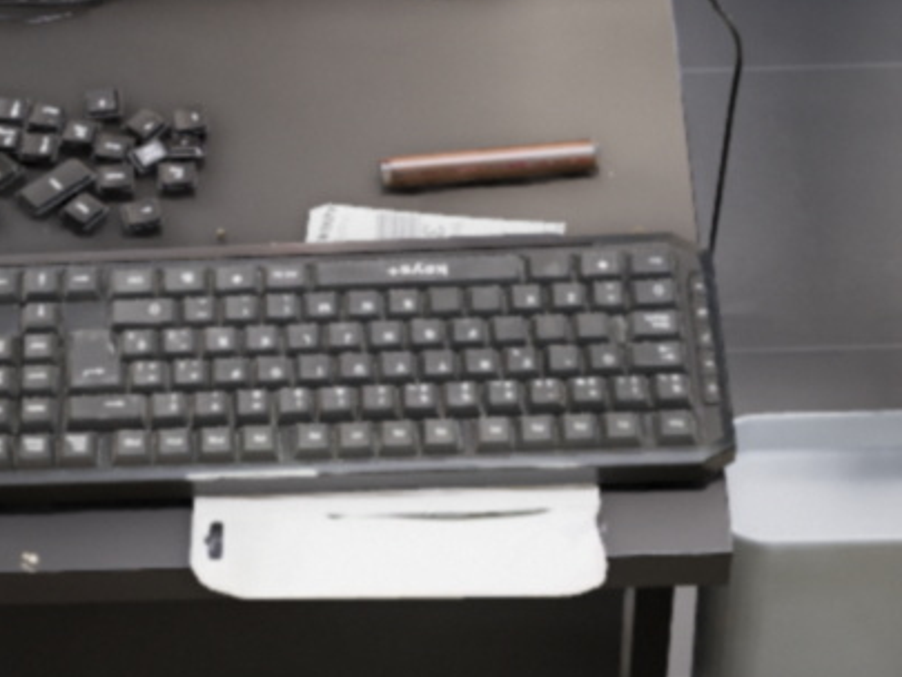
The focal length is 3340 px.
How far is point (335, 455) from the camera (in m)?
1.477
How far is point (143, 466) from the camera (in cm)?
147.7
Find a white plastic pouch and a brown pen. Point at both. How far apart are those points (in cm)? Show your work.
White plastic pouch: pixel (397, 551), depth ≈ 146.0 cm
Brown pen: pixel (442, 163), depth ≈ 159.2 cm
Gap across the image ≈ 17.8 cm
Depth gap = 159.2 - 146.0 = 13.2 cm
Total distance = √(gap across the image² + depth gap²) = √(17.8² + 13.2²) = 22.2 cm
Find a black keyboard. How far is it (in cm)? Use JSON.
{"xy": [620, 390], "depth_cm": 149.0}
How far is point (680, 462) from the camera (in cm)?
147.1
